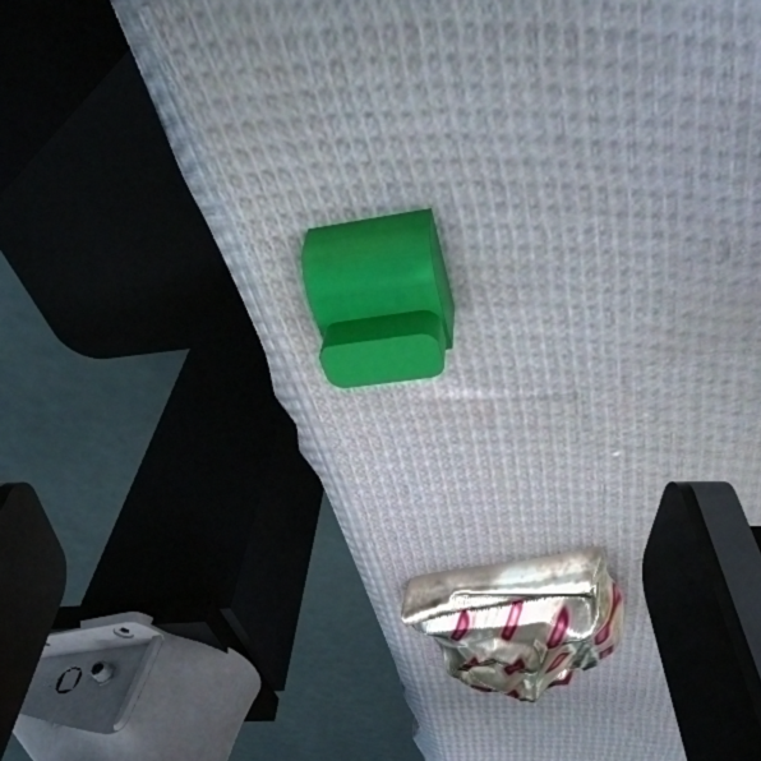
Operator: Say how far the tool tip is from the green block near (x=373, y=321).
(A) 0.08 meters (B) 0.15 meters (C) 0.28 meters
Robot: C
Operator: sideways move needed to align with point (x=690, y=427)?
(A) 0.17 meters to the right (B) 0.17 meters to the left
Robot: A
Operator: how far is point (x=295, y=405) off the gripper centerline, left or right?
(A) 0.06 meters to the right (B) 0.06 meters to the left
Robot: B
Operator: Would a 0.4 meters advance of the TCP along its approach vector fall short of point (x=295, y=405)?
(A) No (B) Yes
Robot: A
Operator: Along the approach vector, what's the offset from the TCP to point (x=139, y=54)?
(A) 0.60 meters (B) 1.28 meters (C) 0.13 meters (D) 0.28 meters
Robot: D
